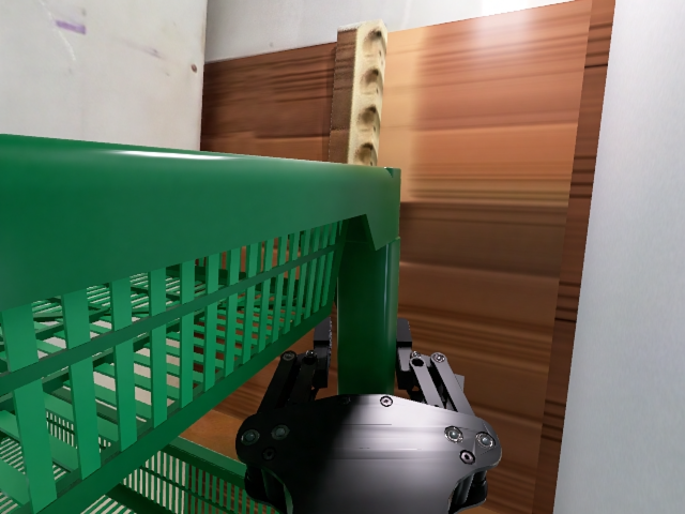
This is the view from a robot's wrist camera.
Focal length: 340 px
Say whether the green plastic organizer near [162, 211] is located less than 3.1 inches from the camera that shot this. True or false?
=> true
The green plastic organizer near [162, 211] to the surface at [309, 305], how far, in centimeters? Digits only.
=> 7.7
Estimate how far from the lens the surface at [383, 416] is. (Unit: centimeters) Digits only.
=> 12.5
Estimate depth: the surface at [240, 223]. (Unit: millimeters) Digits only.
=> 56
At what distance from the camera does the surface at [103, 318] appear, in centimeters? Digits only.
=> 12.8
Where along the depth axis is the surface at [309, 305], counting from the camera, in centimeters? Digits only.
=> 11.5
